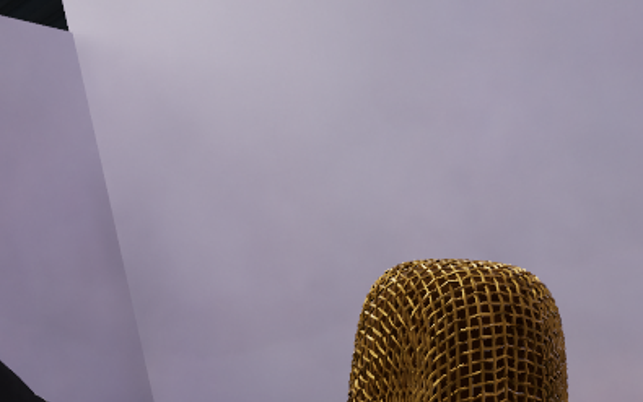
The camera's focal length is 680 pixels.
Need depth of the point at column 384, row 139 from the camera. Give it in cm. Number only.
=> 73.9
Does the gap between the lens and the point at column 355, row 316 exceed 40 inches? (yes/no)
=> no
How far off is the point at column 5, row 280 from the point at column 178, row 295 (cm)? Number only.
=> 20.0
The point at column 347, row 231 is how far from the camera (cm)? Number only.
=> 76.5
